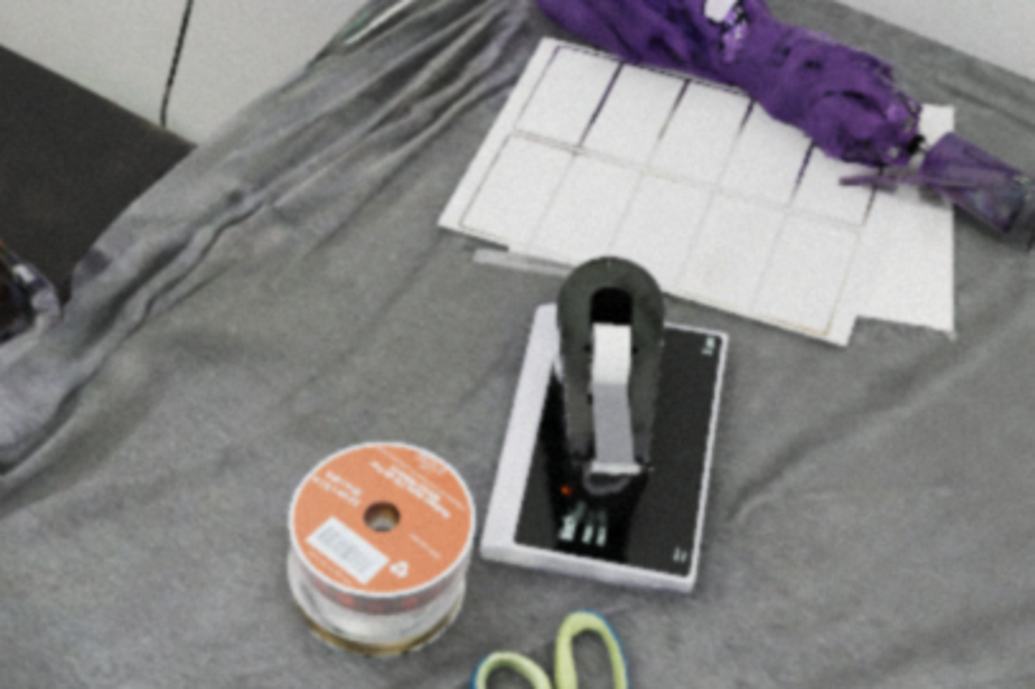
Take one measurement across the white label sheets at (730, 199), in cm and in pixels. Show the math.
True size ≈ 28.1 cm
Edge pixels: (491, 128), (879, 244)
Size in pixels = sqrt((879 - 491)^2 + (244 - 128)^2) = 405 px
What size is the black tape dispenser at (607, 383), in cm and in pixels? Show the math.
True size ≈ 16.4 cm
Edge pixels: (601, 528), (613, 257)
Size in pixels = sqrt((613 - 601)^2 + (528 - 257)^2) = 271 px
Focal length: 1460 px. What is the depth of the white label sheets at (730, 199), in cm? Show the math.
Depth = focal length * true size / size in pixels = 1460 * 28.1 / 405 = 101.3 cm
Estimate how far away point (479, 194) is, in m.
1.005
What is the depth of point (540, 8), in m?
1.109
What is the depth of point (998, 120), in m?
1.054
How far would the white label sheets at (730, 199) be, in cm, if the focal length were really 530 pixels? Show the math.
Depth = focal length * true size / size in pixels = 530 * 28.1 / 405 = 36.8 cm
